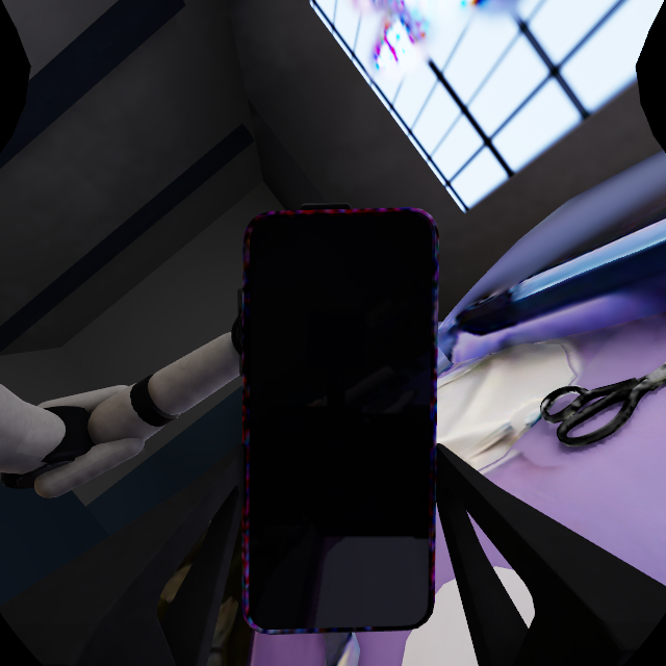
From the camera's viewpoint, is point column 145, row 535 closer in than the black phone located at column 304, row 379? (Y/N)
Answer: Y
For this image, is point column 352, row 605 less than 0.09 m away from the camera? (Y/N)
Answer: N
how much behind point column 293, row 379 is point column 625, row 404
Give it in meters.
Answer: Around 0.200 m deeper.
